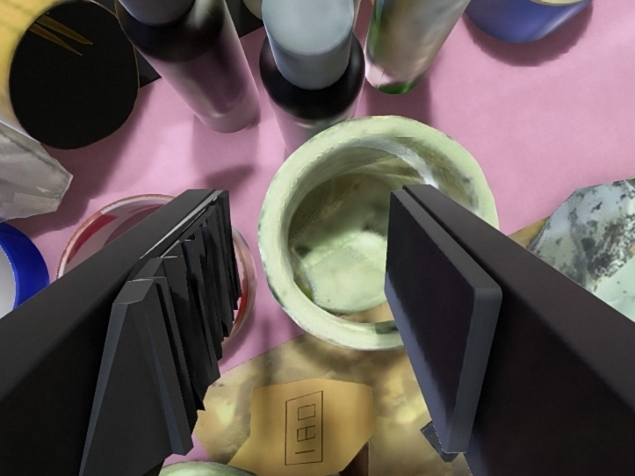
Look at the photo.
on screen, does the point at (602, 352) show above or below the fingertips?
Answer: In the image, the point at (602, 352) is below the fingertips.
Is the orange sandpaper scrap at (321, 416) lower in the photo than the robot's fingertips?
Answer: Yes.
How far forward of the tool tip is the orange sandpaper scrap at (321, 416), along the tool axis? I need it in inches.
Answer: 1.8 inches in the pointing direction.
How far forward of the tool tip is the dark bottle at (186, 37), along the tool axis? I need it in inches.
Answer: 1.6 inches in the pointing direction.
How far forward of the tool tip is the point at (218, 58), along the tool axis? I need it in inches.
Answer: 2.0 inches in the pointing direction.
